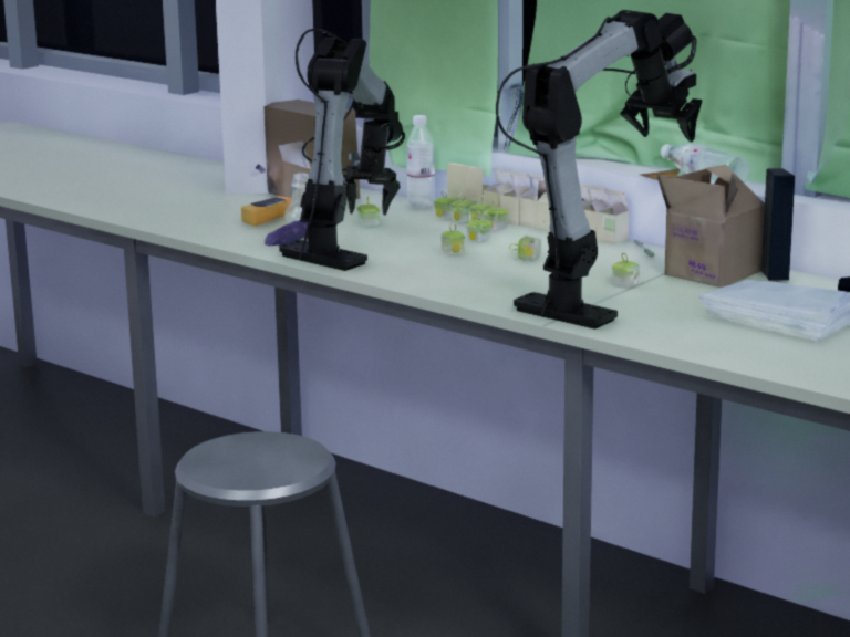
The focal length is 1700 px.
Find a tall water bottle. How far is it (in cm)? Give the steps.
Location: (425, 171)
Opposite edges: (419, 125), (421, 207)
Apparent size = √((421 - 419)² + (207 - 125)²) = 82 px
True size ≈ 19.3 cm
Depth = focal length × true size / apparent size = 1700 × 19.3 / 82 = 400.1 cm
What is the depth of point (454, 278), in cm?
344.7
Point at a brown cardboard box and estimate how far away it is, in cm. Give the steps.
Location: (722, 227)
Opposite edges: (708, 167), (718, 287)
Apparent size = √((718 - 708)² + (287 - 167)²) = 120 px
True size ≈ 25.0 cm
Depth = focal length × true size / apparent size = 1700 × 25.0 / 120 = 354.2 cm
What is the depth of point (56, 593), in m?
3.759
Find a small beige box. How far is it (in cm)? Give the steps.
Location: (609, 228)
Opposite edges: (612, 190), (612, 244)
Apparent size = 244 - 190 = 54 px
True size ≈ 11.7 cm
Depth = focal length × true size / apparent size = 1700 × 11.7 / 54 = 368.3 cm
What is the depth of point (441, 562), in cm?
387.6
